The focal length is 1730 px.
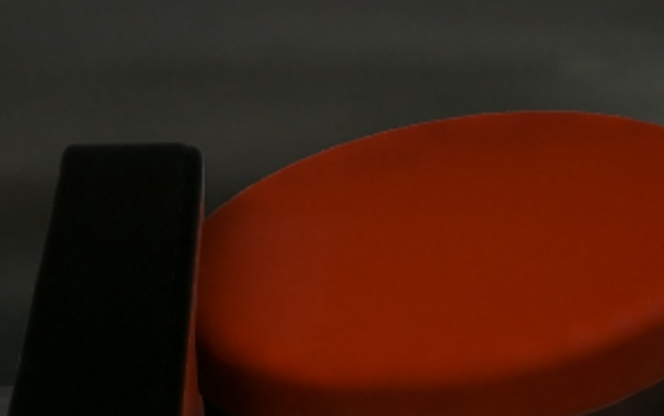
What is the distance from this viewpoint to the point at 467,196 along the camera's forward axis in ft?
0.273

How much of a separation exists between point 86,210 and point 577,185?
2.3cm

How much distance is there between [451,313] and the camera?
0.249ft

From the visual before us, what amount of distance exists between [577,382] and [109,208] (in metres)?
0.022

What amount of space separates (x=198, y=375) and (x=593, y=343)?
1.8cm

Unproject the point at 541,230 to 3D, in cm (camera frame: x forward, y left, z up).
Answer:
(8.0, -1.0, -0.1)

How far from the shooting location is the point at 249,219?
0.084 metres

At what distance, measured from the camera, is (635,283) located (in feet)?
0.248

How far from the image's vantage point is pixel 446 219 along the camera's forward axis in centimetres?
8.2

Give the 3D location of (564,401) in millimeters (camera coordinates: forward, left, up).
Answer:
(75, -10, -8)

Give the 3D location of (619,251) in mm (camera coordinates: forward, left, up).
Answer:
(78, -13, -2)

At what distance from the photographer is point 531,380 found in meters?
0.074

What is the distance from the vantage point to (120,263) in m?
0.074

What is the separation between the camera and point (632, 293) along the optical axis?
75mm

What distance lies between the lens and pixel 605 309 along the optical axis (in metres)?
0.075

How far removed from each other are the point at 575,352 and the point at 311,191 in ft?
0.059

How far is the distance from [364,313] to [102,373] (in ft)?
0.046
